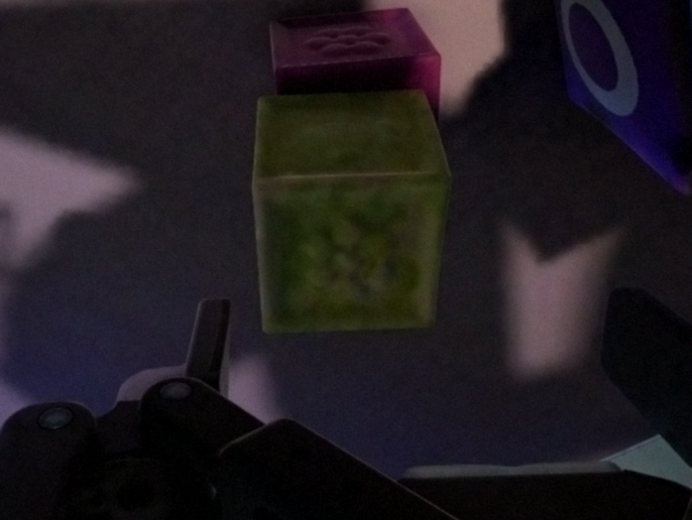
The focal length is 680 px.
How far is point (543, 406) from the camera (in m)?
0.388
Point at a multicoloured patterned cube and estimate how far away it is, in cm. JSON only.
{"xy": [632, 69], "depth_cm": 21.4}
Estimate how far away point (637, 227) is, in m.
0.321
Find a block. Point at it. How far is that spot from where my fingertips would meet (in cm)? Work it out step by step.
Where the fingertips would meet: at (405, 304), depth ≈ 16.9 cm
Block: at (340, 193), depth ≈ 18.2 cm
Forward = object depth - fingertip depth = 18.2 - 16.9 = 1.3 cm
Right of the fingertips ≈ -1.5 cm
Down from the fingertips ≈ -2.8 cm
Distance = √(forward² + right² + down²) = √(1.3² + (-1.5)² + (-2.8)²) = 3.4 cm
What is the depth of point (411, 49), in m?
0.230
